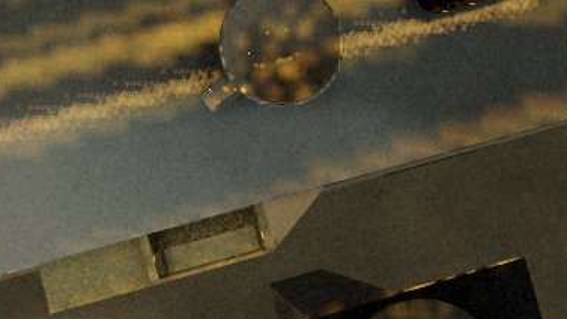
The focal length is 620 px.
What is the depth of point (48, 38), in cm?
58.0
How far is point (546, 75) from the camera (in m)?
0.605
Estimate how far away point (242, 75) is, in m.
0.569
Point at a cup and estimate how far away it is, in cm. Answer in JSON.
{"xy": [300, 53], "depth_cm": 58.1}
